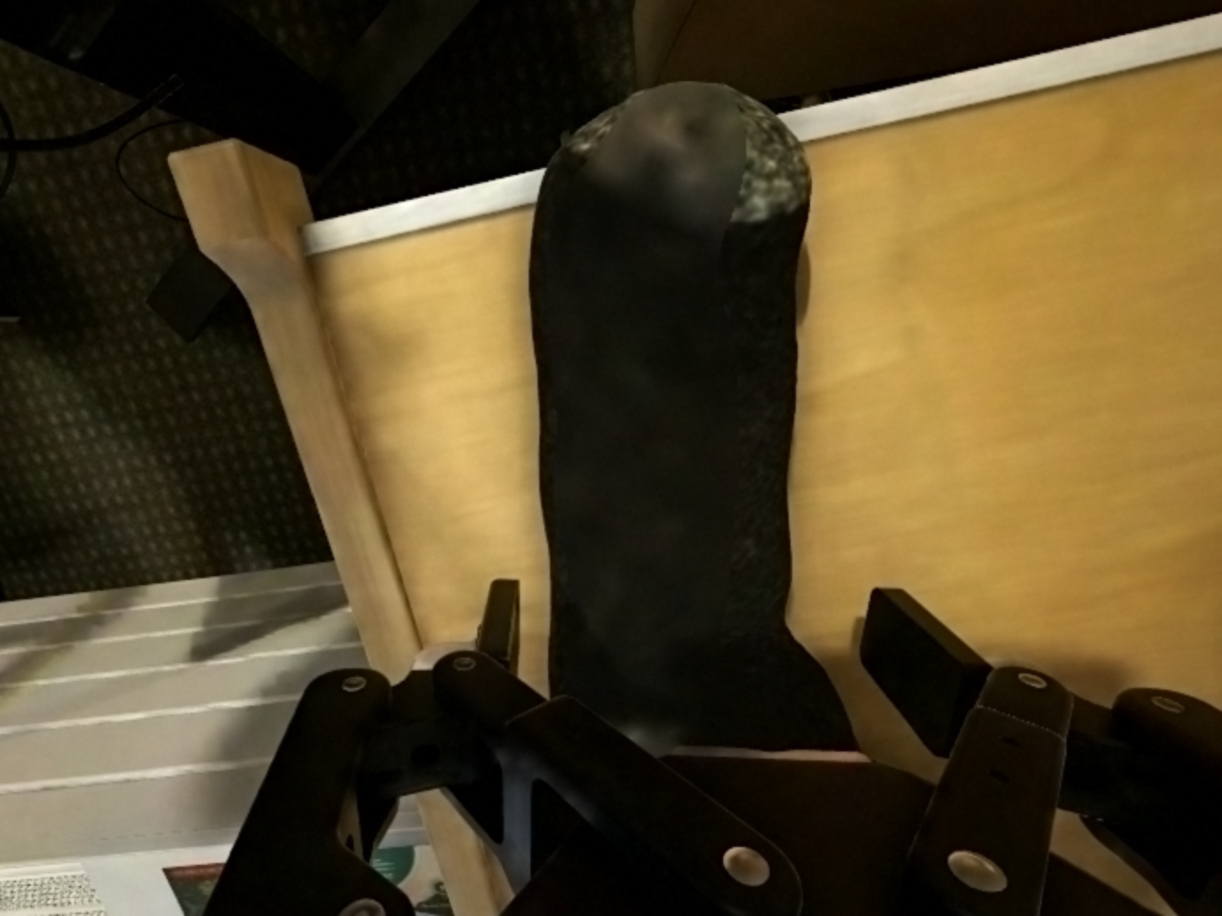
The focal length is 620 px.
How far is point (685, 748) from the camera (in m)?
0.095
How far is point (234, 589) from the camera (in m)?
0.757
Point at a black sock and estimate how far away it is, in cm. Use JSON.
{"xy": [671, 538], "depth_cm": 17.5}
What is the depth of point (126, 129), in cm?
79.2
